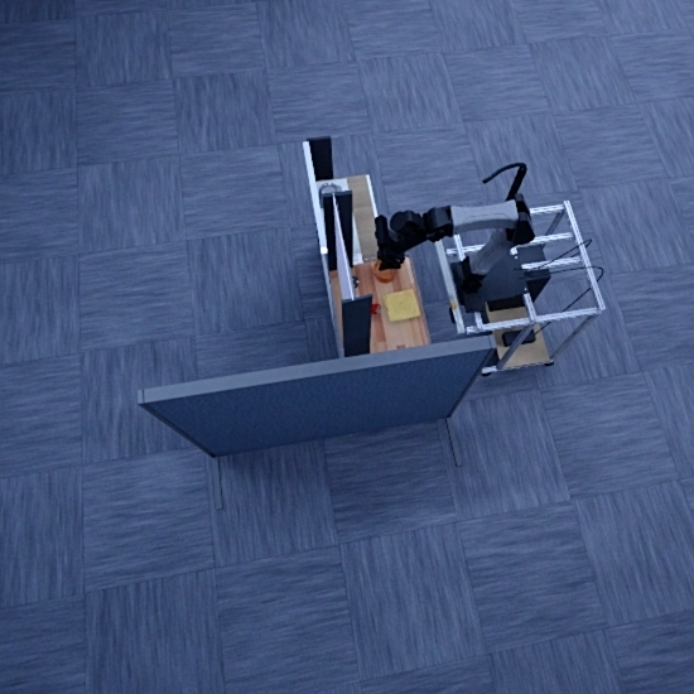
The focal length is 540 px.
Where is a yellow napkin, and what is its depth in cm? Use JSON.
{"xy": [406, 305], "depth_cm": 186.8}
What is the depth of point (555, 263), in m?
1.987
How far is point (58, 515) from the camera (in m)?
2.175
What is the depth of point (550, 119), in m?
2.932
